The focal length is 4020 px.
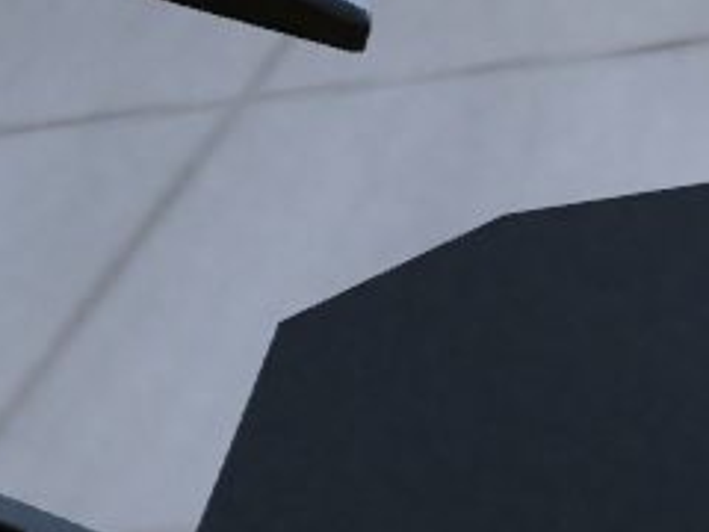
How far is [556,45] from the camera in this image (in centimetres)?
215.0

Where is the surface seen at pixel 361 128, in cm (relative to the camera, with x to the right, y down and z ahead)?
(0.4, -7.1, 209.2)

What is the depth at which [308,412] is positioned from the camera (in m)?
1.11

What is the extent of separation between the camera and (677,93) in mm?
2036

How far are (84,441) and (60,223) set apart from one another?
0.987 feet

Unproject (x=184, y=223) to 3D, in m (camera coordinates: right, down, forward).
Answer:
(-0.085, -0.021, 2.015)

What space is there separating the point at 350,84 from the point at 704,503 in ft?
3.89

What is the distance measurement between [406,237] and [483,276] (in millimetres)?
751

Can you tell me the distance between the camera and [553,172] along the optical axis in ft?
6.45

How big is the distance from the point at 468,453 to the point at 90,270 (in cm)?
93.9

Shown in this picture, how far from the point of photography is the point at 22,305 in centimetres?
195.4

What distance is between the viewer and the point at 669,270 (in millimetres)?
1147

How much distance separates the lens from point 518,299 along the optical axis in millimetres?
1151

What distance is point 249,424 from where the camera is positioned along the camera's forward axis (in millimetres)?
1108

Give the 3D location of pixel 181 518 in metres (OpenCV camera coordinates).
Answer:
(-0.072, 0.105, 1.671)

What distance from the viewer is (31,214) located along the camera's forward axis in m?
2.08
